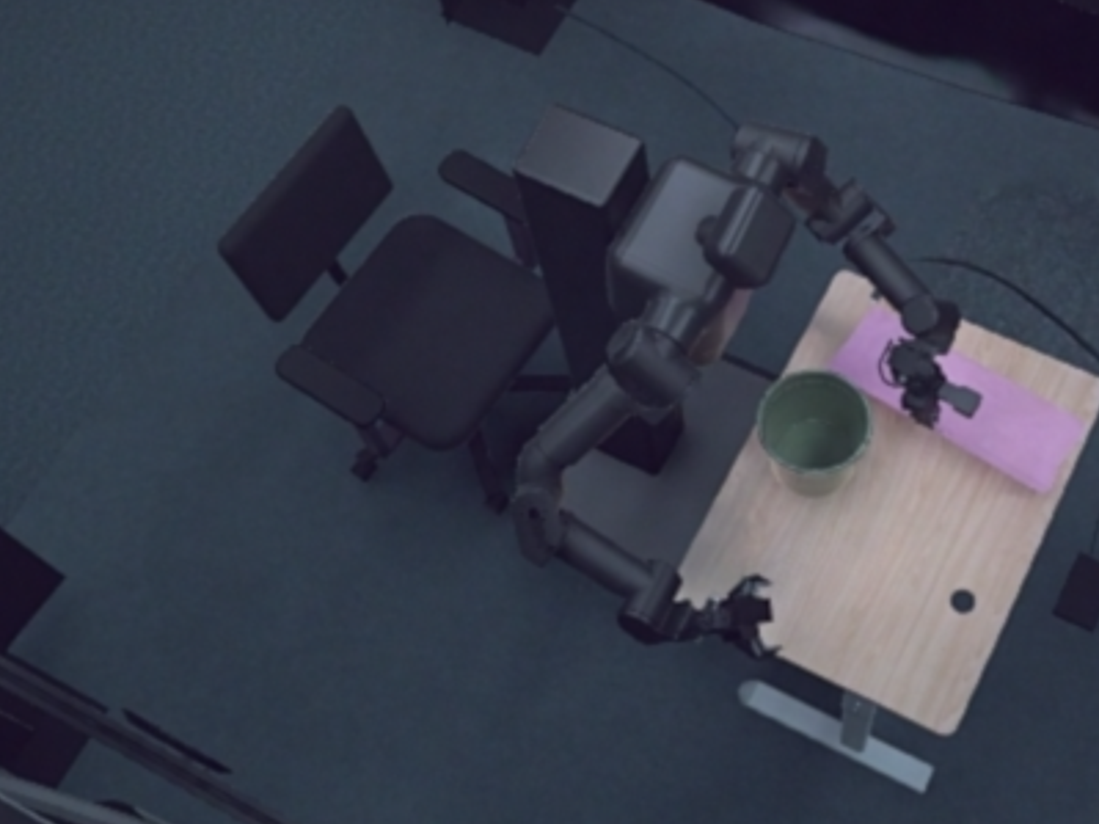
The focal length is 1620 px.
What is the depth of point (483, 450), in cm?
383.1
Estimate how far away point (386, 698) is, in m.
3.686
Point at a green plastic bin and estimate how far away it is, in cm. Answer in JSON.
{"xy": [816, 456], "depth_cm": 321.3}
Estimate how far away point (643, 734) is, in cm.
362.3
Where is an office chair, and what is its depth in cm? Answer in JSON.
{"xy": [425, 329], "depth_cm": 357.8}
